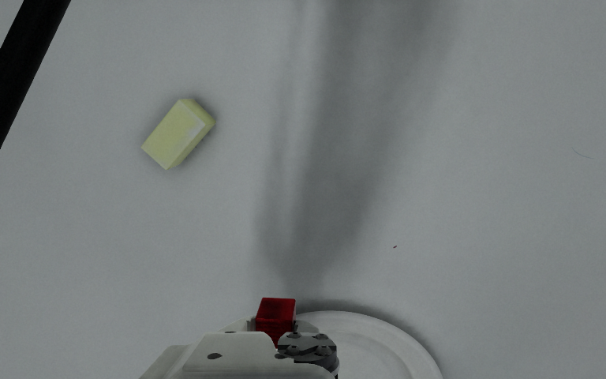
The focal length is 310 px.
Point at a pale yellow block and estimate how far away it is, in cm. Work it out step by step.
Position in the image: (183, 128)
Edges: (154, 160), (201, 106)
Size in pixels = sqrt((201 - 154)**2 + (160 - 106)**2) = 72 px
Physical size ~ 4.4 cm
Distance from the camera = focal length * physical size / size in pixels = 310 * 4.4 / 72 = 18.9 cm
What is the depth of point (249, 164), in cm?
20.7
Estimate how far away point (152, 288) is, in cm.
24.4
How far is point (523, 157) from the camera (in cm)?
19.1
